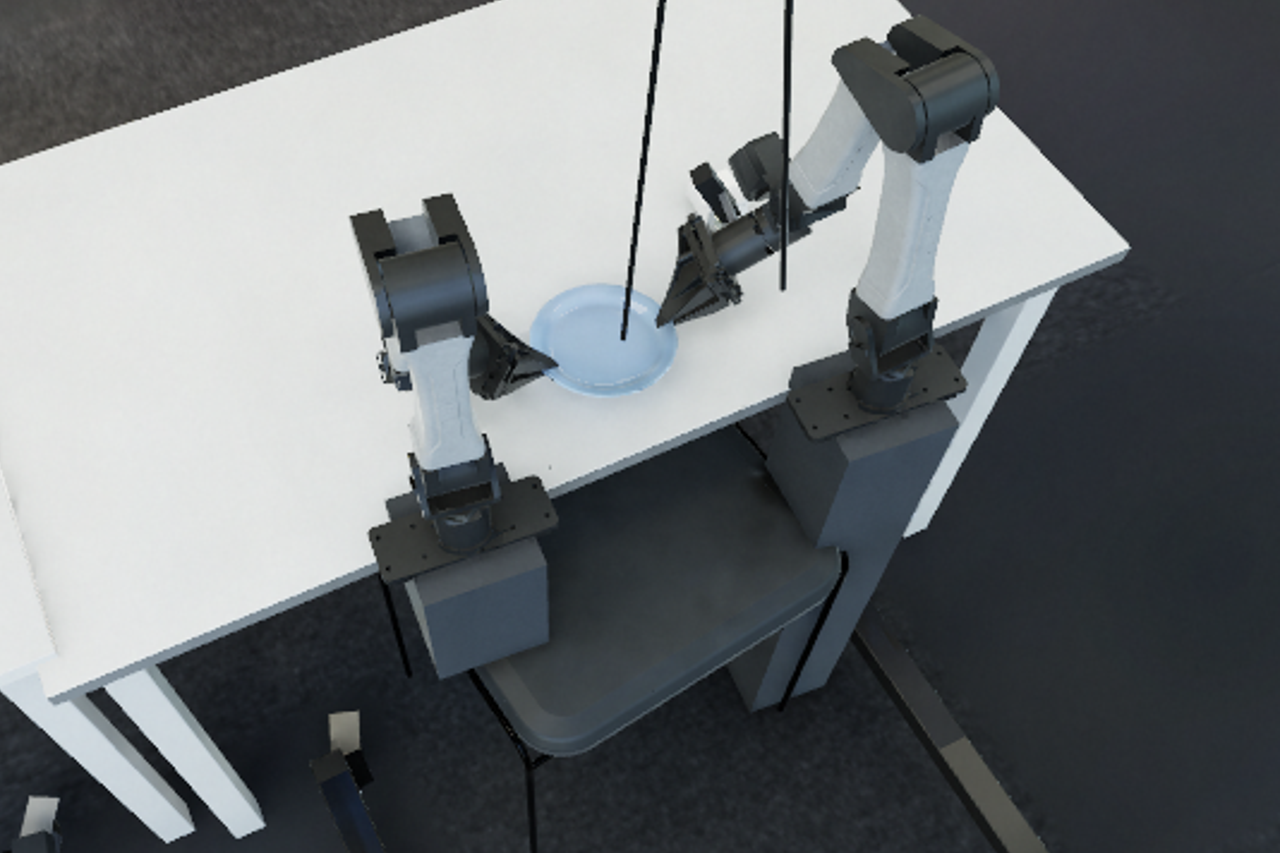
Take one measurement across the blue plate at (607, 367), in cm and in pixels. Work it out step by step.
Real span ≈ 17.5 cm
Edge pixels: (530, 340), (678, 340)
Apparent span = 678 - 530 = 148 px
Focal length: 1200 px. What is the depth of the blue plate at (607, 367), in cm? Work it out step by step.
Distance = focal length * real span / apparent span = 1200 * 17.5 / 148 = 141.9 cm
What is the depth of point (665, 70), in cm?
169.6
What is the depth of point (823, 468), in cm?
141.5
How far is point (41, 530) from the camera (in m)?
1.366
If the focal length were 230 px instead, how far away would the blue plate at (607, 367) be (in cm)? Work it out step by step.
Distance = focal length * real span / apparent span = 230 * 17.5 / 148 = 27.2 cm
